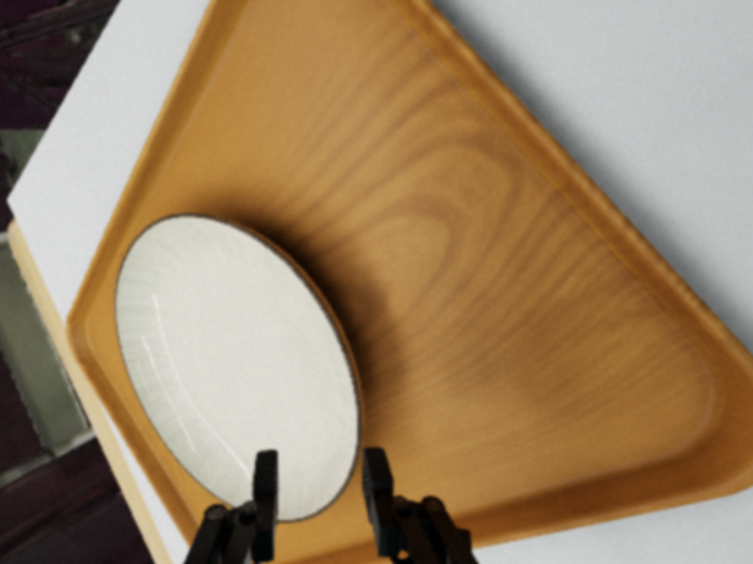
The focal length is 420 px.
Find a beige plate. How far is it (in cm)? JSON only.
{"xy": [236, 301], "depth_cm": 23.9}
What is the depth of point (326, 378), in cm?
21.8
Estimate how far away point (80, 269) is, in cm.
35.8
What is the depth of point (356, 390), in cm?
18.2
